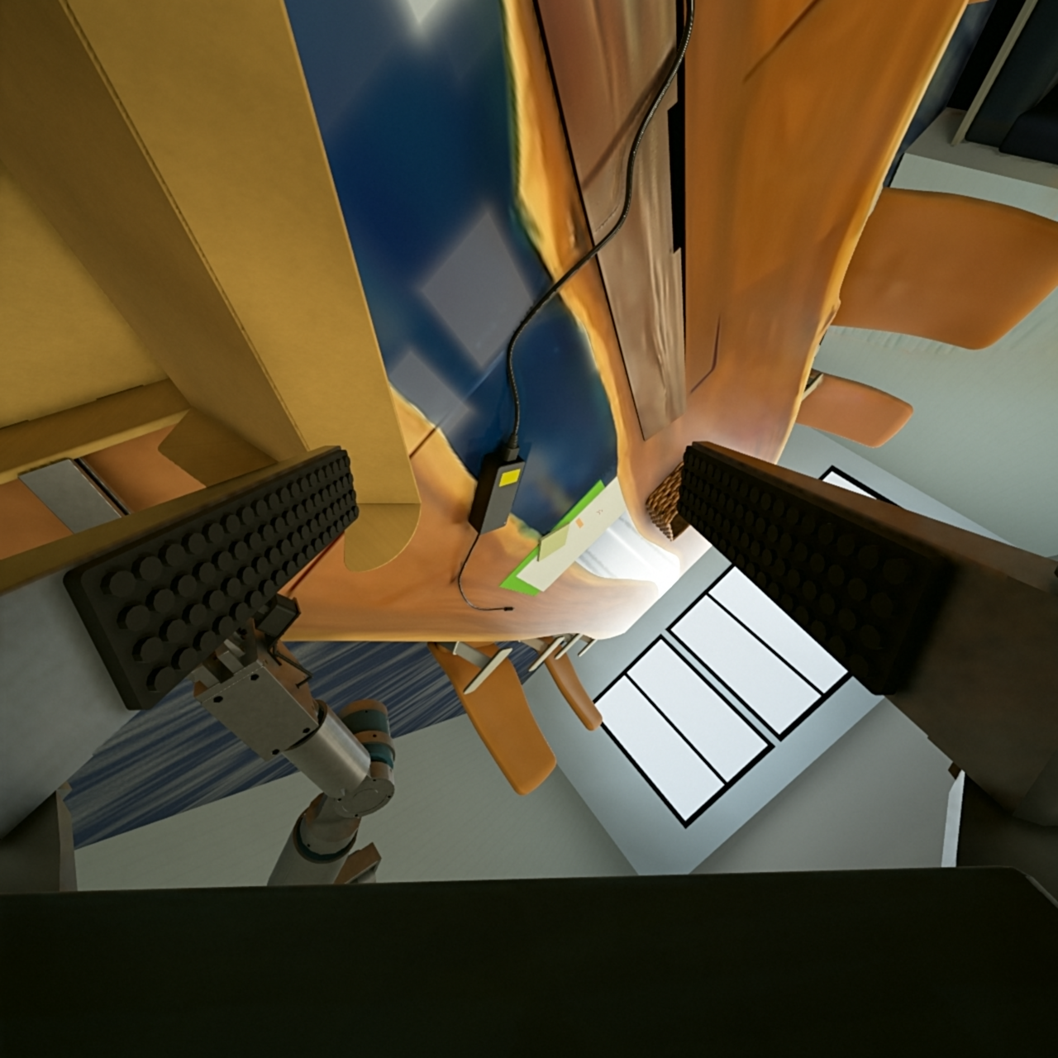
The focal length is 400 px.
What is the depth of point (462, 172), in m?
0.286
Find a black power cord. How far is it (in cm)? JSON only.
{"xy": [669, 78], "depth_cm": 30.5}
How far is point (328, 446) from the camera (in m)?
0.109
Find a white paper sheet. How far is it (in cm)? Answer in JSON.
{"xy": [578, 533], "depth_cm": 91.0}
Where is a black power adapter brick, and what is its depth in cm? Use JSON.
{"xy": [493, 502], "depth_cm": 54.0}
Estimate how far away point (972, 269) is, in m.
0.985
